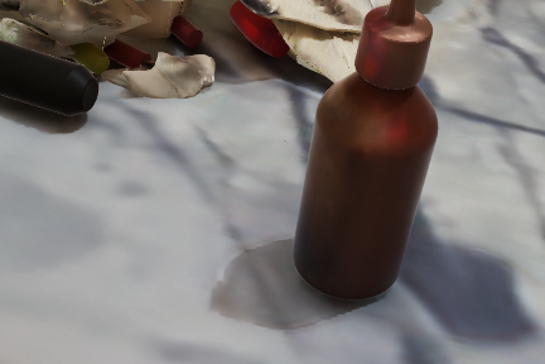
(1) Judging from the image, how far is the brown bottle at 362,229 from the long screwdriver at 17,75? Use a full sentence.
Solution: Measured in 3D, the distance from the brown bottle at 362,229 to the long screwdriver at 17,75 is 7.4 inches.
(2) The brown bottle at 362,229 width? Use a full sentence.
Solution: For the brown bottle at 362,229, the width is 1.7 inches.
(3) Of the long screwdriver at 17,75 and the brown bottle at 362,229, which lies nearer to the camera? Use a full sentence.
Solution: Of the two, the long screwdriver at 17,75 and the brown bottle at 362,229, the one nearest the camera is the brown bottle.
